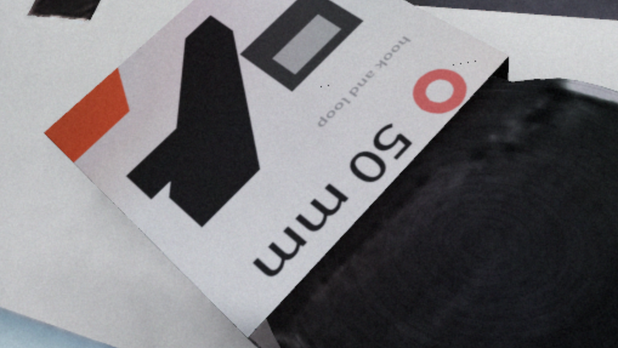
Estimate depth: the spot at (15, 67). Report lengths in inches. 18.8 inches
Can you measure the spot at (66, 29) to the spot at (231, 257) in inches? 9.9 inches
The spot at (351, 112) or the spot at (56, 44): which one is nearer the camera? the spot at (351, 112)
Can you tell how far the spot at (66, 29) is from the camera in inches? 19.1 inches
What's the camera's distance to the spot at (72, 154) in inches? 14.1 inches
